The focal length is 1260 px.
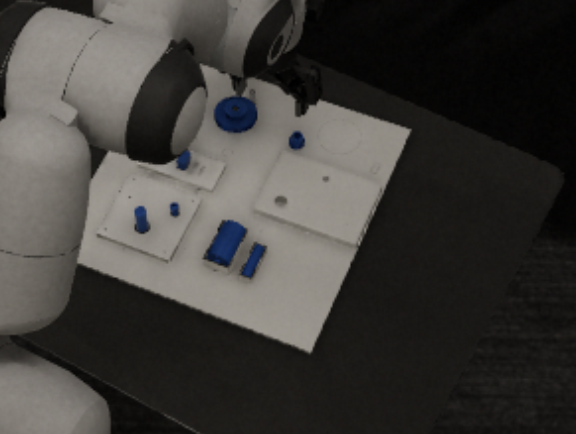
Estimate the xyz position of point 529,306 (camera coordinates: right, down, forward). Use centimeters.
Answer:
(47.4, 17.6, 253.1)

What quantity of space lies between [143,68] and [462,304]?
2.357ft

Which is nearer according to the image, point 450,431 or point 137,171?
point 137,171

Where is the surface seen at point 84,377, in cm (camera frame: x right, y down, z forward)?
(-39.5, 31.1, 242.6)

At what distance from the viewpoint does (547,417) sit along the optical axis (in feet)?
7.893

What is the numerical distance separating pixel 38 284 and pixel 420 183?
789 millimetres

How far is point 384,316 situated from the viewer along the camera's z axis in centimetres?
167.1

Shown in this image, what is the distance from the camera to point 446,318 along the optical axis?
1.671 m

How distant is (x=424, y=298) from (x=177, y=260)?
1.094 feet

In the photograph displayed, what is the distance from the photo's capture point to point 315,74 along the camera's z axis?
5.539 ft

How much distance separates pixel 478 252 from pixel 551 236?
0.935 metres

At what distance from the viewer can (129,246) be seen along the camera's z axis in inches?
67.12

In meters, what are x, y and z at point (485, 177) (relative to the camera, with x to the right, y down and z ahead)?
(0.275, -0.055, 1.791)

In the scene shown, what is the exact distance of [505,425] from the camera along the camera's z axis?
2.395 metres

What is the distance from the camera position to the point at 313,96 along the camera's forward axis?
67.35 inches

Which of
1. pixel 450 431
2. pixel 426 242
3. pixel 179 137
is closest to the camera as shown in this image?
pixel 179 137

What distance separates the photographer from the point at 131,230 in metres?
1.715

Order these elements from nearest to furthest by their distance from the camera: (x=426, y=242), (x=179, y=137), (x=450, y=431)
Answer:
(x=179, y=137) → (x=426, y=242) → (x=450, y=431)

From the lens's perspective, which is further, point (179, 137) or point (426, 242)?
point (426, 242)

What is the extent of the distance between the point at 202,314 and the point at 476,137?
478 mm

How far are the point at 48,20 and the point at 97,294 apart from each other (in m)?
0.615

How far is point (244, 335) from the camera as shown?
5.415ft

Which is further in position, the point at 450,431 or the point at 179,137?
the point at 450,431
